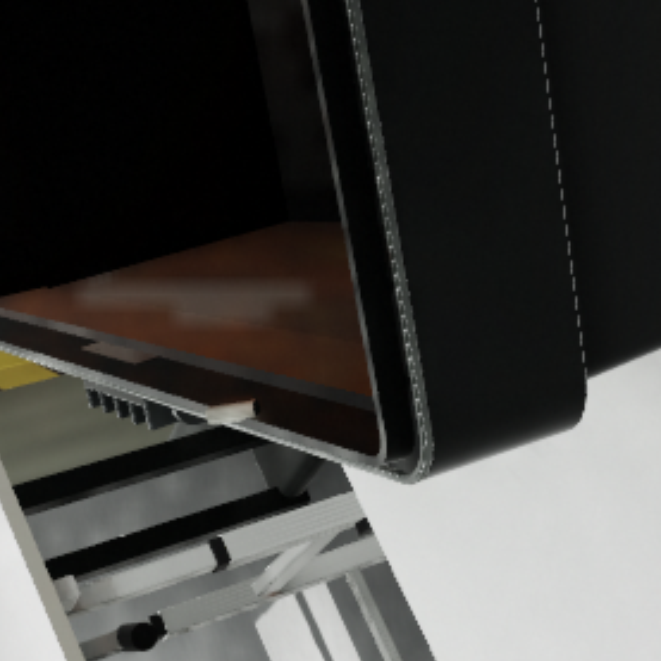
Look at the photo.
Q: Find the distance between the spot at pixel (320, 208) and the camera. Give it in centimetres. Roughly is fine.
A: The estimated depth of the spot at pixel (320, 208) from the camera is 58 cm.
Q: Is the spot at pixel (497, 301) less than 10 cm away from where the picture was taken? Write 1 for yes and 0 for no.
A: 0
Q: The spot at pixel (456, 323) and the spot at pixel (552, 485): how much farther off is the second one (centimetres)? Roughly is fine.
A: Relative to the spot at pixel (456, 323), the spot at pixel (552, 485) is further back by 24 cm.
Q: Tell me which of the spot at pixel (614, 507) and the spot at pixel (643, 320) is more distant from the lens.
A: For the spot at pixel (614, 507) versus the spot at pixel (643, 320), the deeper object is the spot at pixel (614, 507).
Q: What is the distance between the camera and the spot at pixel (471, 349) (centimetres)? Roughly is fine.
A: Looking through the camera, the spot at pixel (471, 349) is about 25 cm away.
